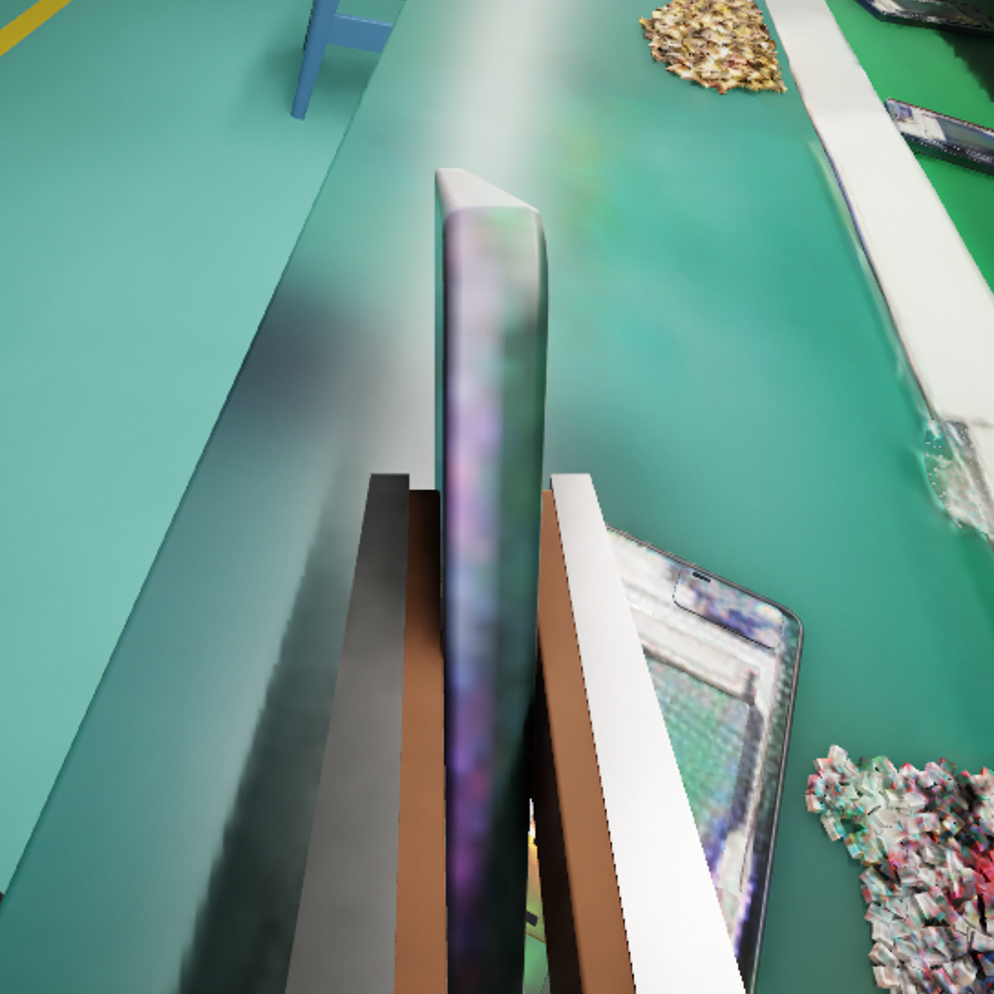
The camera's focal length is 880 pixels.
forward gap from fingertips along the gripper's axis to the long white strip at [972, 370] (centimetres)	28.7
sideways move to the long white strip at [972, 370] (centimetres; positive means right)	25.3
